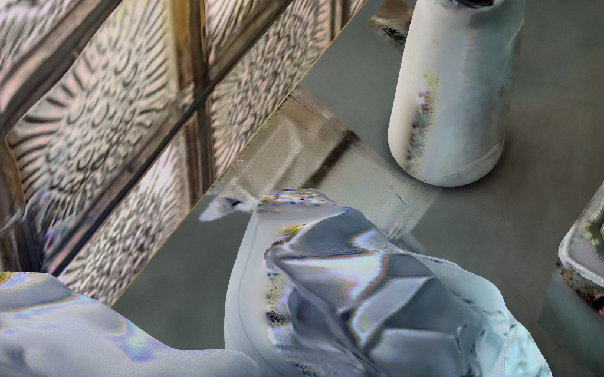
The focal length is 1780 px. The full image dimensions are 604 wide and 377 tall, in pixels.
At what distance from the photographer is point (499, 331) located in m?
0.966

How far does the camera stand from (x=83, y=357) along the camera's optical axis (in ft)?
2.912

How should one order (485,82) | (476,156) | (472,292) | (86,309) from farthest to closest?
(476,156), (485,82), (472,292), (86,309)

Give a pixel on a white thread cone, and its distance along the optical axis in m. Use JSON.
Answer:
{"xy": [438, 133], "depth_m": 1.091}

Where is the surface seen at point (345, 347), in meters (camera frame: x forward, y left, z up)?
(0.932, -0.023, -0.083)

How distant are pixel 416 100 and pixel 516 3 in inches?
3.97

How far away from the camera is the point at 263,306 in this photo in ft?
3.078

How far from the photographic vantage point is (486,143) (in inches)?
43.62

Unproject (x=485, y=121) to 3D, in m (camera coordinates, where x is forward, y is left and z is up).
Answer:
(1.083, -0.112, 0.041)

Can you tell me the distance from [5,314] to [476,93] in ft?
1.040

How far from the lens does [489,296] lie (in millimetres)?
977

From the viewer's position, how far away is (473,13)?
1003 mm

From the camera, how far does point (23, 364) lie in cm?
87.4

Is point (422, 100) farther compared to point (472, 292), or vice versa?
point (422, 100)

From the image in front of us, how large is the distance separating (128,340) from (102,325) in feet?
0.060

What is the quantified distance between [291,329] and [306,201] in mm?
97

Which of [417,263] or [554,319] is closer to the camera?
[417,263]

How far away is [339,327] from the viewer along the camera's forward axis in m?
0.937
